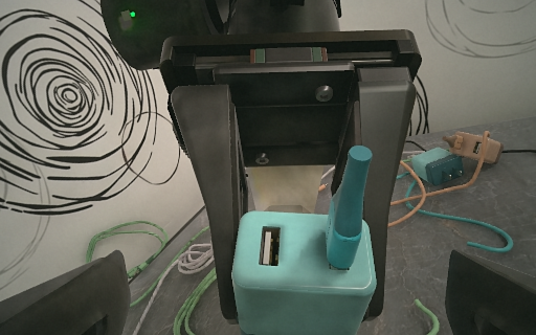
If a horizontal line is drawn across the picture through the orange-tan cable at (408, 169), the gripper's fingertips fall below it.
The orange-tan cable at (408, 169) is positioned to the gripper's right.
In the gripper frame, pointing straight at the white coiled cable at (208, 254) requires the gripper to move down.
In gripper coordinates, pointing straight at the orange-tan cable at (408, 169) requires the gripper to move down.
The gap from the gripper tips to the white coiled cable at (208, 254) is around 36.8 cm.
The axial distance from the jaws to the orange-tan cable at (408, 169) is 28.8 cm.
